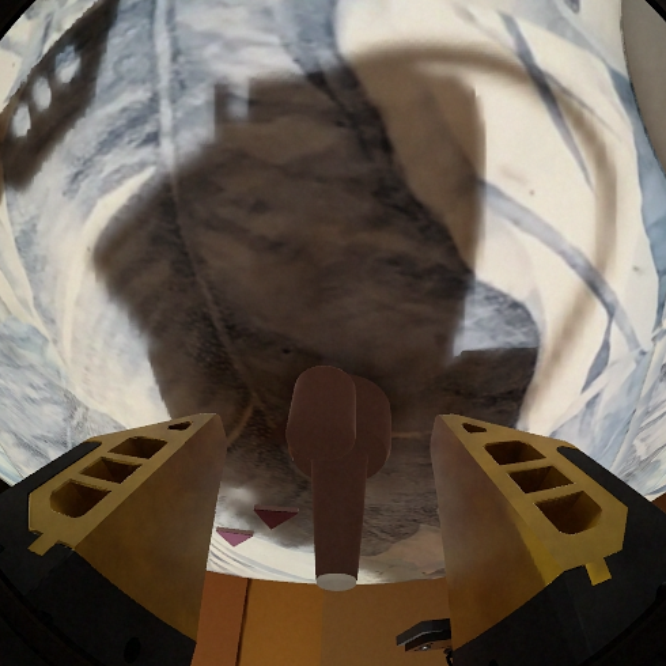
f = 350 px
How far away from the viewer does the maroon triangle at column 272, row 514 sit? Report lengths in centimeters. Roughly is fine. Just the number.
14
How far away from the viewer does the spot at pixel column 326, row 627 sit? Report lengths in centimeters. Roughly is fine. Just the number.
56
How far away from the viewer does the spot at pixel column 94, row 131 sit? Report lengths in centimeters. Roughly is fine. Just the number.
7
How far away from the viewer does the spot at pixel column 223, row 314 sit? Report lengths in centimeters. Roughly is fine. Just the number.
9
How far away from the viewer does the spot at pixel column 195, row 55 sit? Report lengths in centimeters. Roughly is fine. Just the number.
6
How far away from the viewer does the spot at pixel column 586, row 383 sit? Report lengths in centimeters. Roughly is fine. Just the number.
10
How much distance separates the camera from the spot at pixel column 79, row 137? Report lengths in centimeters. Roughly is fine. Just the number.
7
